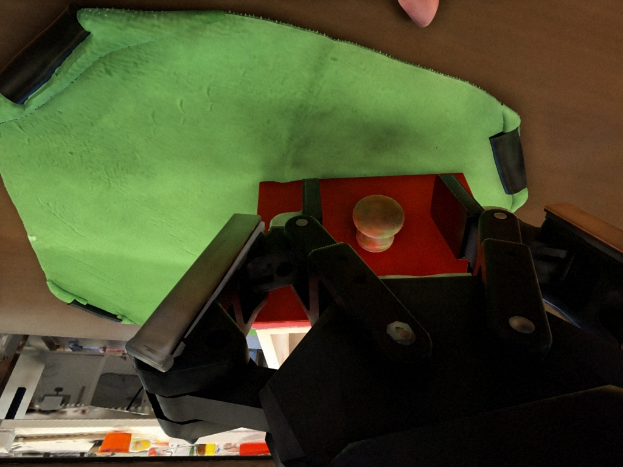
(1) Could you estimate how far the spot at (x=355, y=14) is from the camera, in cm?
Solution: 14.5 cm
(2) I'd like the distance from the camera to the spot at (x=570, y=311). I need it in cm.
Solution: 11.7 cm
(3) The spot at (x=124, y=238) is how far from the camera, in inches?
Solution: 9.6 in
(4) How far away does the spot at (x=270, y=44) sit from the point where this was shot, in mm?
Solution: 149 mm
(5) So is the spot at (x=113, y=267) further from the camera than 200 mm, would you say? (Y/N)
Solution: Y
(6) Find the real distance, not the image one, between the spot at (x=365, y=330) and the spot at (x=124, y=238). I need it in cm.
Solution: 21.5 cm
